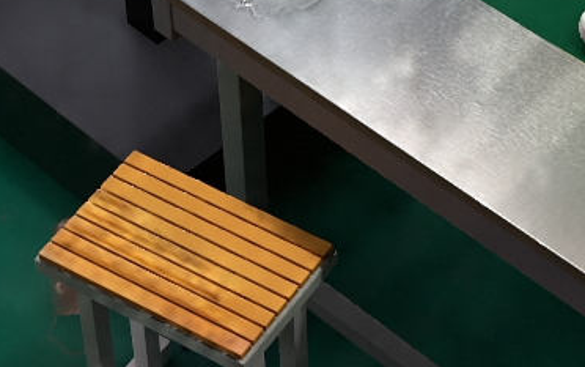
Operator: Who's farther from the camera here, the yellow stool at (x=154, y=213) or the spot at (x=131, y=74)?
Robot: spot at (x=131, y=74)
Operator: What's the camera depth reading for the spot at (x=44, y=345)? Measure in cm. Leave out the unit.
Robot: 398
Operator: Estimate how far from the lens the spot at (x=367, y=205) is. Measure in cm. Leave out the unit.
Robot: 417
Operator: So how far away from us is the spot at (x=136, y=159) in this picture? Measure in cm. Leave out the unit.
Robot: 356
